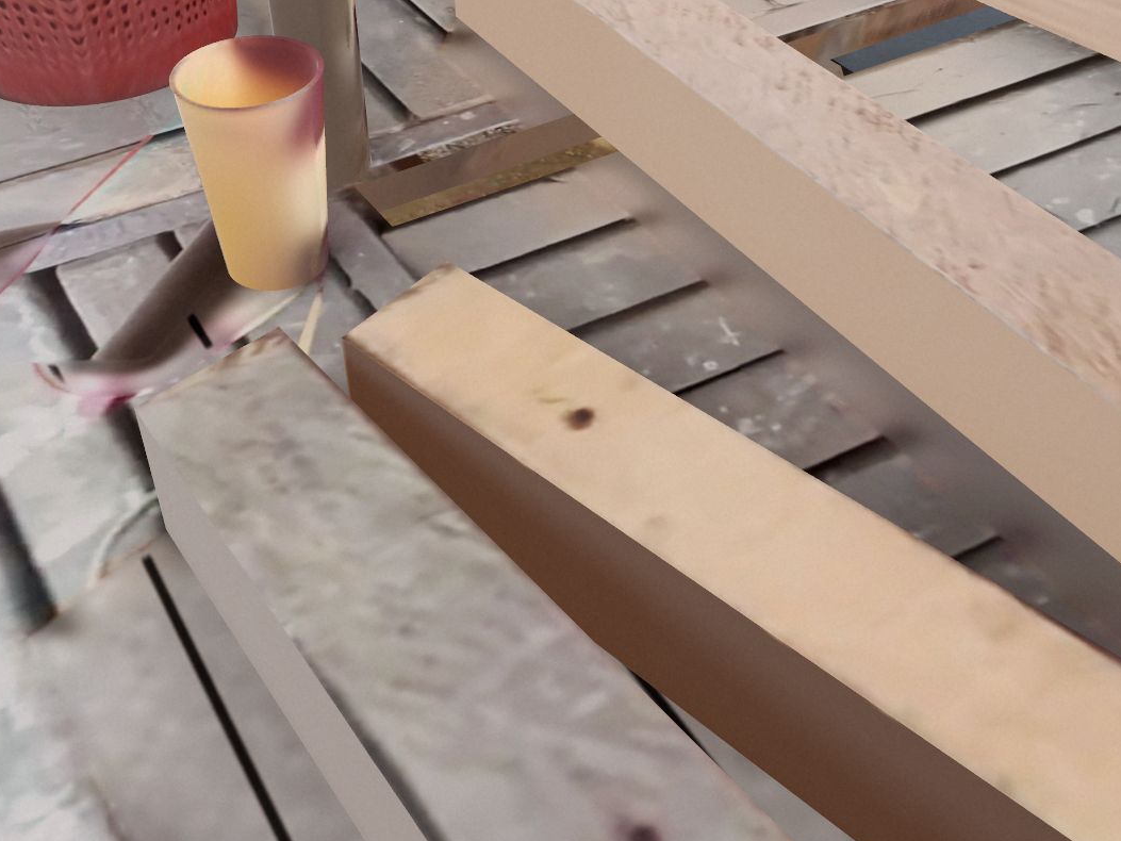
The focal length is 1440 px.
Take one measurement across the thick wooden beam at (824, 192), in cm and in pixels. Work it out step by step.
True span ≈ 10.5 cm
Edges: (762, 269), (891, 111)
Span in pixels = √((891 − 762)² + (269 − 111)²) = 204 px
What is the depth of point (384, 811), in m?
0.49
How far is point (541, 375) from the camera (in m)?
0.61
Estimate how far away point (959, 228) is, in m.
0.68
